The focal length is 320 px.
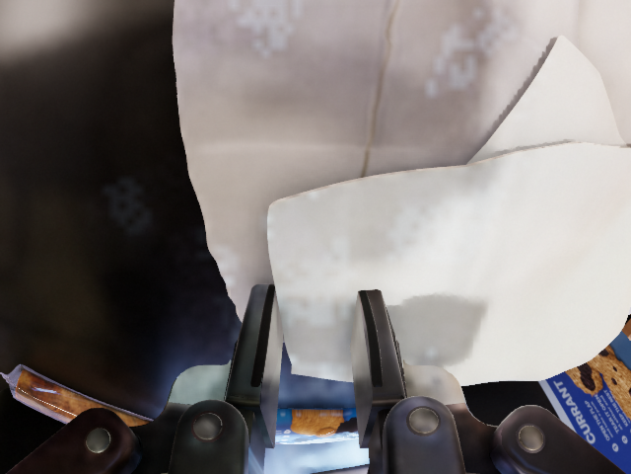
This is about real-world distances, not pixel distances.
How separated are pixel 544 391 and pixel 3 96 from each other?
0.846 feet

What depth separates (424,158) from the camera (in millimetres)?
68

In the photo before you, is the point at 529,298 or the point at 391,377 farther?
the point at 529,298

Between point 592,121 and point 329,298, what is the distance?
0.289 ft

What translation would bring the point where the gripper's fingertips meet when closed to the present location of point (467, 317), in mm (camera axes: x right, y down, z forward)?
(48, 6, 4)

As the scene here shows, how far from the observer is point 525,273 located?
87 millimetres

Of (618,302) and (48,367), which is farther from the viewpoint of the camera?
(48,367)

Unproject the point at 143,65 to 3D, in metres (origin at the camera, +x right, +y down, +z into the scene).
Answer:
(-0.047, -0.046, 0.070)

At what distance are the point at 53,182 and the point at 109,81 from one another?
4.2 centimetres

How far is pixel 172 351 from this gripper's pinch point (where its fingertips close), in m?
0.092

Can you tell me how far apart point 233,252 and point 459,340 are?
7.8cm

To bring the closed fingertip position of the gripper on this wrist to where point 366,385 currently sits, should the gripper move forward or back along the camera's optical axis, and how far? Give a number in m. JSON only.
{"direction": "back", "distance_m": 0.029}

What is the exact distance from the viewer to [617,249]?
3.60 inches

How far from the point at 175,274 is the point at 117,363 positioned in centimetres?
8.2

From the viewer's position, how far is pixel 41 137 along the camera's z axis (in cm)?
7.3

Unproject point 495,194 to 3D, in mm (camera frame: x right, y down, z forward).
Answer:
(42, -10, 67)

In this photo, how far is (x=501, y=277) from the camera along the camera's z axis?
8.5 cm

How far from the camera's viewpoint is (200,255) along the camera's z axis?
0.353 ft

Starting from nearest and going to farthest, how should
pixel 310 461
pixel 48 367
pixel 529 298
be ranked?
pixel 529 298, pixel 48 367, pixel 310 461

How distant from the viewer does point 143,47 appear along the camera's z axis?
0.220ft

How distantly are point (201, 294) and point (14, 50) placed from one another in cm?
11.2

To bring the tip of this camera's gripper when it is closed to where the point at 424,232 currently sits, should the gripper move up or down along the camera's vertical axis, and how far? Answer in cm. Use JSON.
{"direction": "up", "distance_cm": 2.1}

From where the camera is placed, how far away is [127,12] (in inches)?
2.37

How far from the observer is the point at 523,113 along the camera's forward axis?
5.8 centimetres

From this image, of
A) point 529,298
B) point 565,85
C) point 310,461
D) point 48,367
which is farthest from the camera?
point 310,461

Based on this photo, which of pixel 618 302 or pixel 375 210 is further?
pixel 618 302

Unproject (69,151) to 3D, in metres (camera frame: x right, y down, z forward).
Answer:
(-0.078, -0.027, 0.078)
